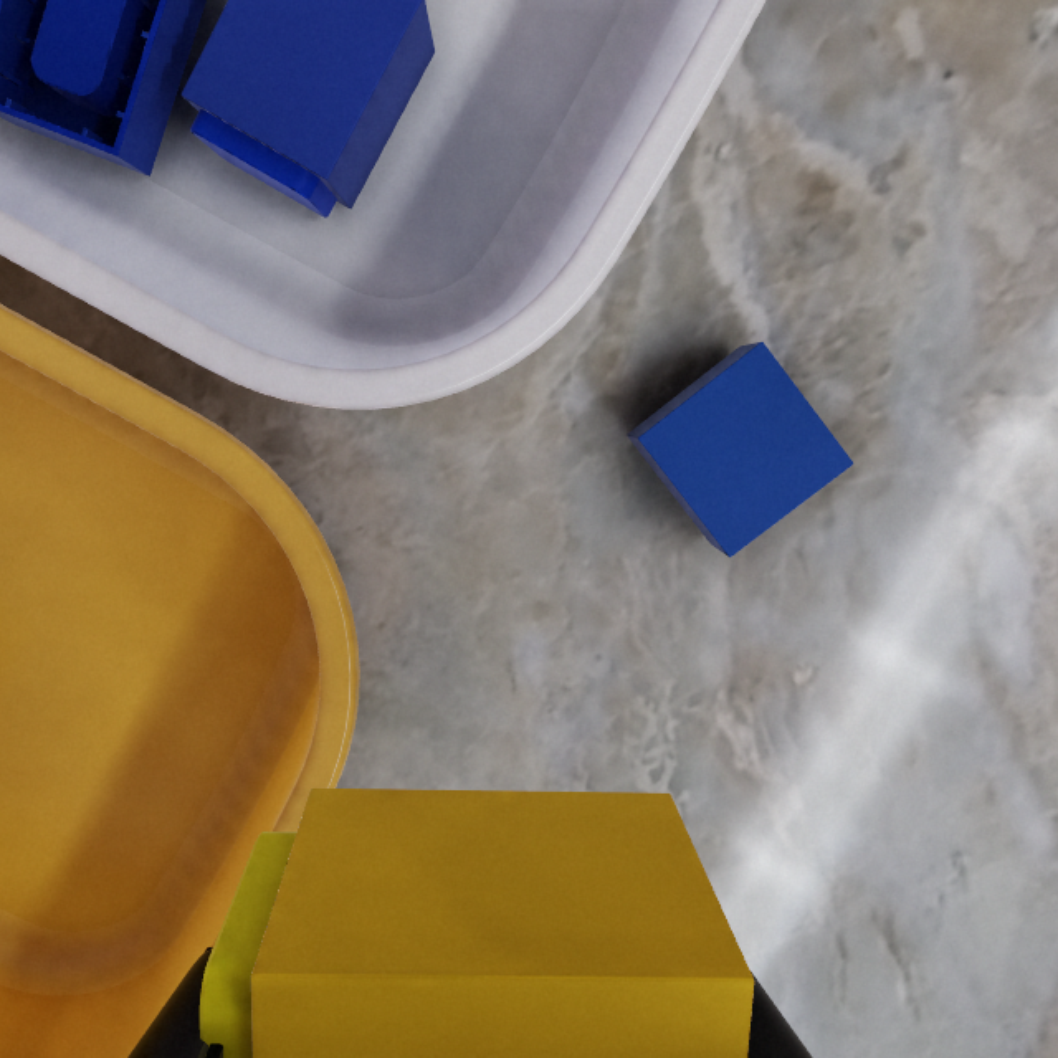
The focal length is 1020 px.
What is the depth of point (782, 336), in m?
0.231
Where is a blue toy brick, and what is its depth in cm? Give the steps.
Position in the image: (338, 73)
Opposite edges: (215, 24), (398, 121)
Size in pixels = √((398 - 215)² + (121 - 24)²) = 207 px
Actual size ≈ 4.2 cm
Distance from the camera = focal length × actual size / size in pixels = 1020 × 4.2 / 207 = 20.7 cm
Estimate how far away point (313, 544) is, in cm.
17.0
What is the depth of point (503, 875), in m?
0.091
